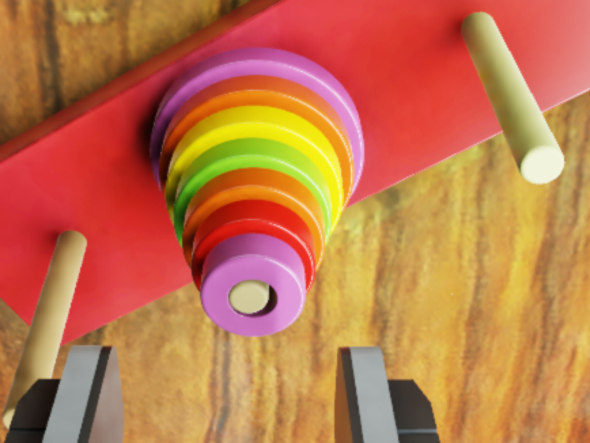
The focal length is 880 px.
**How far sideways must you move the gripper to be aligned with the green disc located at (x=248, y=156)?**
0.1 inches to the right

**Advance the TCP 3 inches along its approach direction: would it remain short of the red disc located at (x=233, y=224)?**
no

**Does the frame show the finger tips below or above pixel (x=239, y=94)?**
below

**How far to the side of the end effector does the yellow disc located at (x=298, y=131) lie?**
0.5 inches to the right

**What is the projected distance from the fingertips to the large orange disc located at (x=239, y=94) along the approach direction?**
approximately 2.8 inches

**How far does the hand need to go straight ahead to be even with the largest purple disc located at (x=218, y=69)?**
approximately 3.1 inches

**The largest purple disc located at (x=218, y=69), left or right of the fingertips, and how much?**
0.2 inches to the left

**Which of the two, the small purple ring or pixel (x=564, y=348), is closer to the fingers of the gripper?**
the small purple ring

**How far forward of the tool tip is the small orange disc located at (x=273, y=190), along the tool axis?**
approximately 1.8 inches

